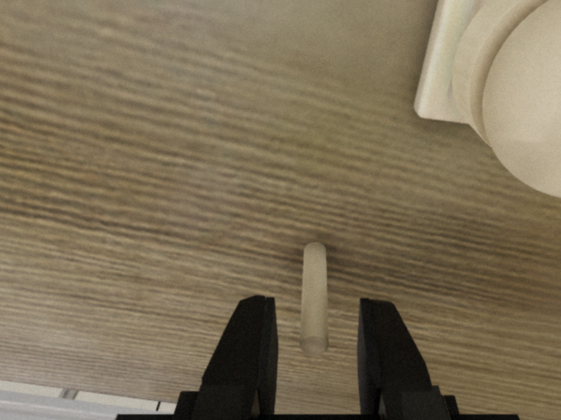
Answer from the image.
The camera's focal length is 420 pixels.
Prompt: How far apart are the jaw tips and the spot at (122, 280)?
Response: 3.7 inches.

Prompt: Distance the end effector must still advance to draw level with the spot at (388, 152)?
Response: 1.5 inches.

Prompt: Find the distance between the spot at (466, 322) and the camera.
Response: 7.7 inches.

Prompt: Should the end effector go left or right so it's aligned with the spot at (466, 322)?
Response: Right.

Prompt: Say whether the spot at (388, 152) is left of the gripper.
Response: Nope.

